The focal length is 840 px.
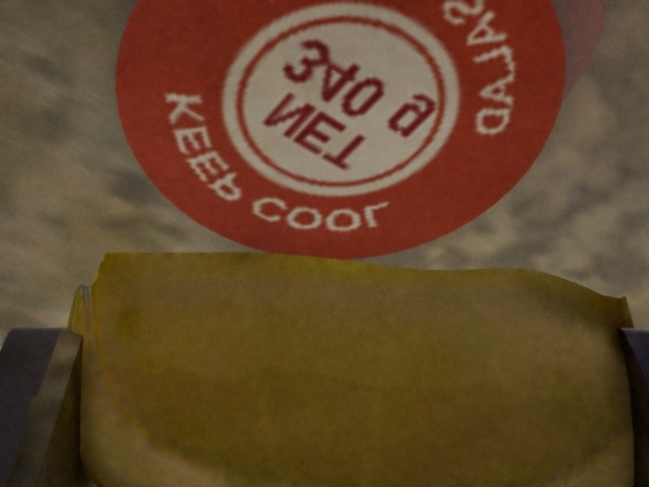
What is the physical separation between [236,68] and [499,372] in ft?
0.148

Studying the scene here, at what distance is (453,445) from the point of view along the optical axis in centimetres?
7.4

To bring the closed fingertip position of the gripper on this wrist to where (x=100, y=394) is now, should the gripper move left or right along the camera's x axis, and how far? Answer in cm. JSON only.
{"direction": "left", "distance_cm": 2.2}

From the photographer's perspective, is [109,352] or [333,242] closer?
[109,352]

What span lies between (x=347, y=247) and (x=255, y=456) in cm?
4.9

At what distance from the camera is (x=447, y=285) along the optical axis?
0.256 ft

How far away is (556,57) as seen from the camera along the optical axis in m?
0.096

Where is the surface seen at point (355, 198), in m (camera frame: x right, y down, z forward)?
(0.004, -0.006, 0.110)

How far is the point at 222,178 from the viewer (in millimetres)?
107

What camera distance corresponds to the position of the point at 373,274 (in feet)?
0.256

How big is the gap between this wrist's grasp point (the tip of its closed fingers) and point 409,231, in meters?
0.034

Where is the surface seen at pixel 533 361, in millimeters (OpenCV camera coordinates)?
(19, 11, 76)

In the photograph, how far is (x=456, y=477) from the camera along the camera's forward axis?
0.074 meters

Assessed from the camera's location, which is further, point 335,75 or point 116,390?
point 335,75

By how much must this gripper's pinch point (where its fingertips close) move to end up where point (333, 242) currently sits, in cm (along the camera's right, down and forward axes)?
(-0.2, -1.4, 3.0)

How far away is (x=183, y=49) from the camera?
3.67 inches

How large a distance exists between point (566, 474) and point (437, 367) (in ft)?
0.047

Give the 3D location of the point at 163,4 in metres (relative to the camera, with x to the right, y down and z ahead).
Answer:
(-0.017, -0.025, 0.089)

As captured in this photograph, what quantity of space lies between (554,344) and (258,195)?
47 mm

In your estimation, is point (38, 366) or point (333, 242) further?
point (333, 242)

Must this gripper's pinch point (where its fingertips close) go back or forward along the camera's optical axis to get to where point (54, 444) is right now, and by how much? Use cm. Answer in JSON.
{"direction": "back", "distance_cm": 2.0}

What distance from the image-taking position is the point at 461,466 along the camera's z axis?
2.91 inches

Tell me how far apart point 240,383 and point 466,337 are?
0.021 m

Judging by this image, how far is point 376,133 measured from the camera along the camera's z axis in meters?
0.103
